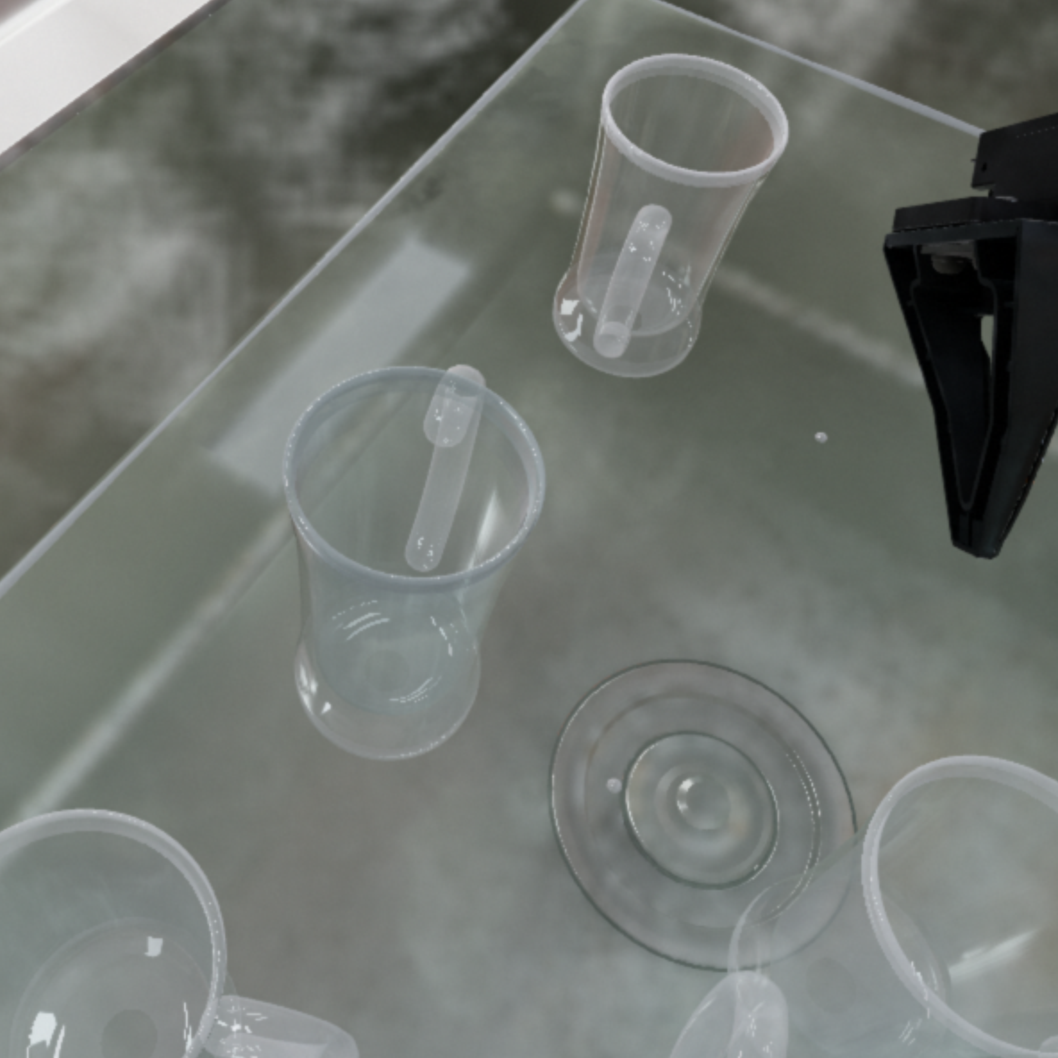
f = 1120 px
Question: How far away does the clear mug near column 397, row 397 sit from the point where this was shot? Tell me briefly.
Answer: Roughly 34.4 cm.

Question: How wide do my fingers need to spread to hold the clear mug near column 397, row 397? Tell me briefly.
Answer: 7.3 cm, roughly.

